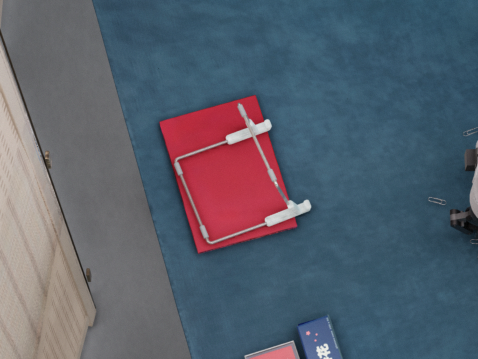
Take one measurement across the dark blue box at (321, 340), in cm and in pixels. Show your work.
Physical size ≈ 5.2 cm
Edges: (303, 347), (336, 336)
Apparent size = √((336 − 303)² + (347 − 336)²) = 35 px
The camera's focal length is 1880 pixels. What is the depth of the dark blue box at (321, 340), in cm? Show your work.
Distance = focal length × physical size ÷ apparent size = 1880 × 5.2 ÷ 35 = 279.3 cm
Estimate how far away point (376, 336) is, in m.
2.83
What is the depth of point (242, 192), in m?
2.90
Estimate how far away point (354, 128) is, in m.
2.94
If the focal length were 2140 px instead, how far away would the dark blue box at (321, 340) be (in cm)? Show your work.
Distance = focal length × physical size ÷ apparent size = 2140 × 5.2 ÷ 35 = 317.9 cm
